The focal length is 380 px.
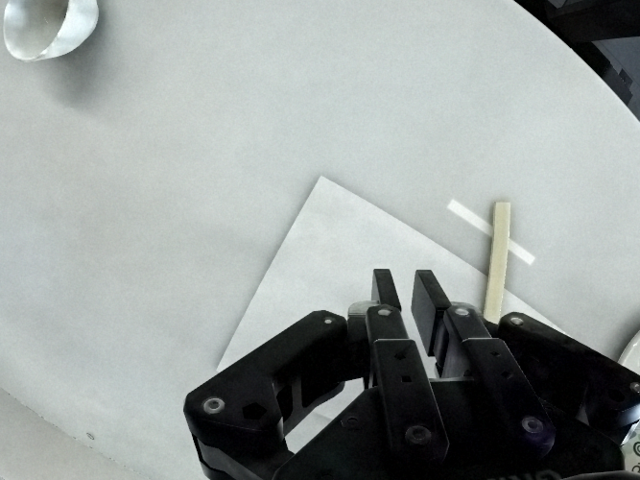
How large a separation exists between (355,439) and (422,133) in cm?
19.0

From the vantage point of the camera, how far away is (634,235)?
22.6 centimetres

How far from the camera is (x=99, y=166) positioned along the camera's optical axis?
0.237 meters

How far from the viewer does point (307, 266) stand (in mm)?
252

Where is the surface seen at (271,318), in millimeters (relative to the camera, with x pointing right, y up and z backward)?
(-36, -57, -269)

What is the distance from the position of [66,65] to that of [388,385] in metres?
0.288

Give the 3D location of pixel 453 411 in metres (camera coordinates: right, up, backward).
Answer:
(0.032, -0.040, -0.079)

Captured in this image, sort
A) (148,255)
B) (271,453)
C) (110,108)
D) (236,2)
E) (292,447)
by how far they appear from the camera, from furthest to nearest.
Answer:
1. (292,447)
2. (148,255)
3. (110,108)
4. (236,2)
5. (271,453)

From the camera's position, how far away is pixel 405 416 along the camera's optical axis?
0.070 meters

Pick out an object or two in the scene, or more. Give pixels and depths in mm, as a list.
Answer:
- cream spoon (489,313): 247 mm

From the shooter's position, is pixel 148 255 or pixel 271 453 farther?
pixel 148 255

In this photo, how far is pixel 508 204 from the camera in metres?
0.226

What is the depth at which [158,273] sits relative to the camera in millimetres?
264

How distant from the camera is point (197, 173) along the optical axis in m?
0.236

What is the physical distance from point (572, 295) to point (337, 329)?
9.36 inches

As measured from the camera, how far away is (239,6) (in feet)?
0.646

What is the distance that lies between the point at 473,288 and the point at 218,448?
0.718ft

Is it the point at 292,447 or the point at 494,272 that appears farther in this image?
the point at 292,447
